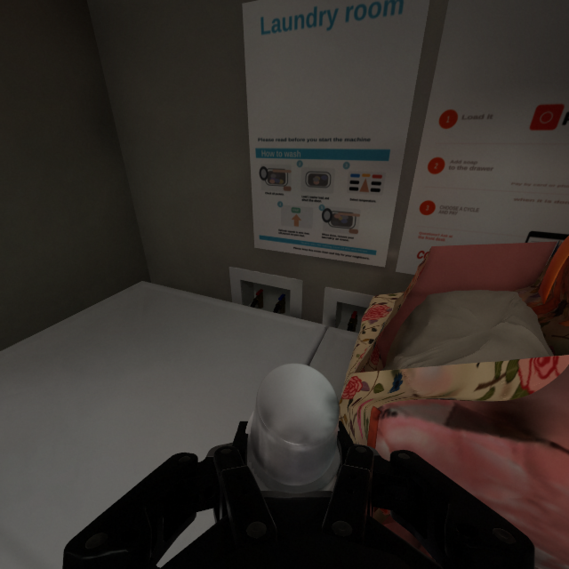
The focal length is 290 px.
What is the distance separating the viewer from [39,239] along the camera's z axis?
2.701 ft

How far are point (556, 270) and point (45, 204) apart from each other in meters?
1.12

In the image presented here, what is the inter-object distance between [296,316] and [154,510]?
887 millimetres

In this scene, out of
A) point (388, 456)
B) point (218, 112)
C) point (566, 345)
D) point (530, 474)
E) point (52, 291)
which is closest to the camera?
point (530, 474)

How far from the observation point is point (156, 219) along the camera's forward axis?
1071 mm

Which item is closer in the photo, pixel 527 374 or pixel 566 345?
pixel 527 374

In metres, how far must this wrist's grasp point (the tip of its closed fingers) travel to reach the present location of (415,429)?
0.10

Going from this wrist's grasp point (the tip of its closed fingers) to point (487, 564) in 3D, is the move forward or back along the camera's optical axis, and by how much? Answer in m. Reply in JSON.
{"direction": "back", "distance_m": 0.102}

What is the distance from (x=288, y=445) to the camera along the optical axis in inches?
5.27

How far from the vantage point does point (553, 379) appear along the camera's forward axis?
177 millimetres

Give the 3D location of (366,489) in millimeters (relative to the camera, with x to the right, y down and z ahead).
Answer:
(30, 74, 106)

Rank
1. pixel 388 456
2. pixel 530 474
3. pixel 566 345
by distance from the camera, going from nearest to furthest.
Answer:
pixel 530 474 → pixel 388 456 → pixel 566 345

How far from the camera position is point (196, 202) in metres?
0.97

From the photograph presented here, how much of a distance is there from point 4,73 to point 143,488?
1.02 metres

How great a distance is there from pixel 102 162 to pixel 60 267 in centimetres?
36.3

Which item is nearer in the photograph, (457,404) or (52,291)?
(457,404)

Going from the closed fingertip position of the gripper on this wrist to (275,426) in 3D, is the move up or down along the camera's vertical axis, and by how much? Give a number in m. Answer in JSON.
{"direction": "up", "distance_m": 0.027}

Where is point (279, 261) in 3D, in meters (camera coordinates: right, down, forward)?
(-0.016, -0.072, 0.933)

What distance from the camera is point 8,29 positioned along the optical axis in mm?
688

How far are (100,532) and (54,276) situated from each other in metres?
1.01

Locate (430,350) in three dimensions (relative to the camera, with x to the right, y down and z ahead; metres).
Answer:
(0.154, 0.070, 0.308)

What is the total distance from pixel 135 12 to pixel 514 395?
1143 millimetres

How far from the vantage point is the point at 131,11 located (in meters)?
0.79

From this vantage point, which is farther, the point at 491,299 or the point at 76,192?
the point at 76,192

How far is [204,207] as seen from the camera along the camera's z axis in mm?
964

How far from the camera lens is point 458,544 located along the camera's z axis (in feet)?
0.28

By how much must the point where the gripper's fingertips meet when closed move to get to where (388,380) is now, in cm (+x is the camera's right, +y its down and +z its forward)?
(9.1, -0.9, 8.0)
